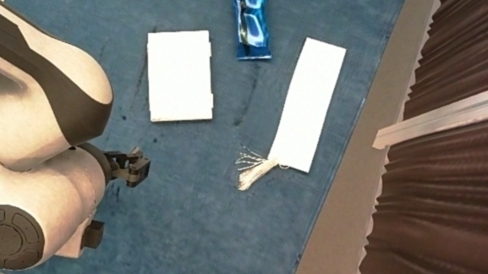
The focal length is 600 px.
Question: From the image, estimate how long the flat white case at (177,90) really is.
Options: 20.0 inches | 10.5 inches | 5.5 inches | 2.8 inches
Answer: 5.5 inches

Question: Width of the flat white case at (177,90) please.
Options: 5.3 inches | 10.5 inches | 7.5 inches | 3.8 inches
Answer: 3.8 inches

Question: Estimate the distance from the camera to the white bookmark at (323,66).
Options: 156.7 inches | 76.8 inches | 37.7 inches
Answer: 37.7 inches

